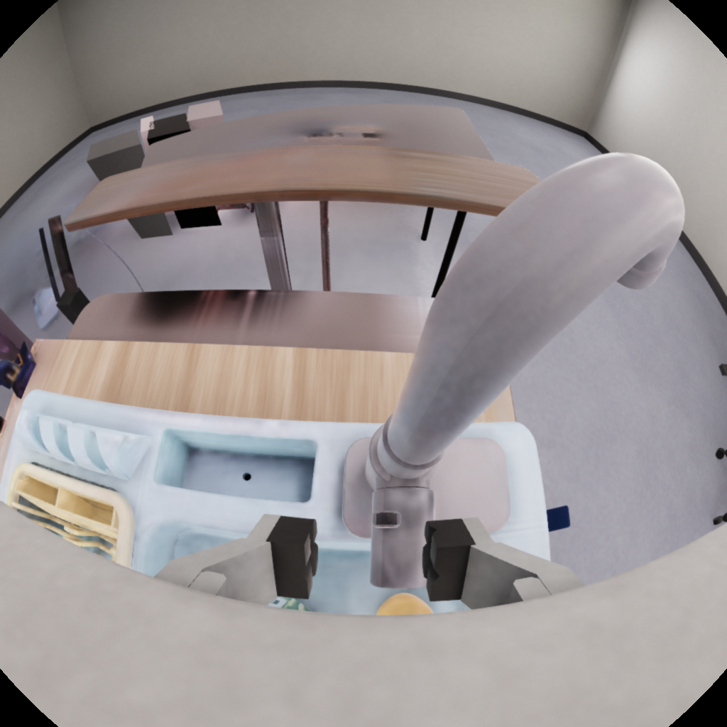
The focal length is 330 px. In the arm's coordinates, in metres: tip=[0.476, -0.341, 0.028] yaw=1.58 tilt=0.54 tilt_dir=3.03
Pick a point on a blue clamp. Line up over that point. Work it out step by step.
Blue clamp: pixel (9, 373)
Going straight down, the gripper lands at: (361, 537)
Gap right in the image ≈ -0.420 m
Gap up in the image ≈ 0.091 m
Image right, in the arm's axes = (cos(yaw), sin(yaw)) = (cos(1.58), sin(1.58)) = (-0.009, 1.000)
Image up, in the arm's axes = (-sin(yaw), cos(yaw)) = (-1.000, -0.009)
Move = gap right * image right + gap up * image up = -0.420 * (-0.009, 1.000) + 0.091 * (-1.000, -0.009) = (-0.087, -0.421) m
New position = tip + move = (0.476, -0.341) + (-0.087, -0.421) = (0.389, -0.762) m
Length of the move = sqrt((-0.087)^2 + (-0.421)^2) = 0.430 m
Lined up to begin with (within 0.02 m)? 0.430 >= 0.02, so no
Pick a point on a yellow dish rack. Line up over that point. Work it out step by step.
Yellow dish rack: pixel (107, 517)
Going straight down, the gripper lands at: (361, 537)
Gap right in the image ≈ -0.179 m
Gap up in the image ≈ -0.016 m, ignoring height (the point only appears above the landing spot because of the viewpoint)
Image right, in the arm's axes = (cos(yaw), sin(yaw)) = (cos(1.58), sin(1.58)) = (-0.009, 1.000)
Image up, in the arm's axes = (-sin(yaw), cos(yaw)) = (-1.000, -0.009)
Move = gap right * image right + gap up * image up = -0.179 * (-0.009, 1.000) + (-0.016) * (-1.000, -0.009) = (0.018, -0.179) m
New position = tip + move = (0.476, -0.341) + (0.018, -0.179) = (0.494, -0.520) m
Length of the move = sqrt(0.018^2 + (-0.179)^2) = 0.180 m
Lined up to begin with (within 0.02 m)? 0.180 >= 0.02, so no
